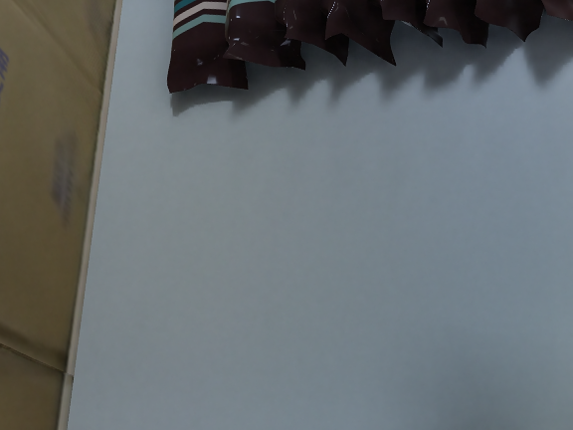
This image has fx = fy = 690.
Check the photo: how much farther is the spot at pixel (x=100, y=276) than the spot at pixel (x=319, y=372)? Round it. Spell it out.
four centimetres

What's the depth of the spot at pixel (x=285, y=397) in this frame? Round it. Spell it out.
twenty-five centimetres

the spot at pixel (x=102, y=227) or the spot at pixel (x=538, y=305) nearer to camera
the spot at pixel (x=538, y=305)

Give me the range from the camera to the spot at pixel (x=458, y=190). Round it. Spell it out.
twenty-seven centimetres

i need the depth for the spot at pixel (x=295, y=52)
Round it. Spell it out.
thirty-one centimetres

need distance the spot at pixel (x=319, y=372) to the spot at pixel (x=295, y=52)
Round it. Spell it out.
fourteen centimetres

